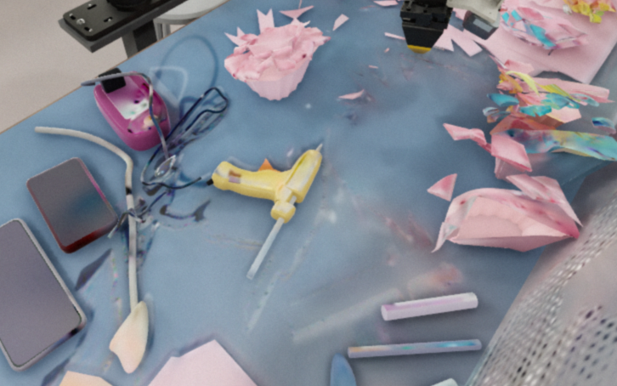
The cream leaf-shaped tag at (x=131, y=338) has a depth from the camera of 392 mm.
Measured from the camera, the crumpled pink paper at (x=484, y=220) is 540 mm away.
The actual distance between the crumpled pink paper at (x=484, y=220) and the cream leaf-shaped tag at (x=131, y=338) is close to 422 mm.
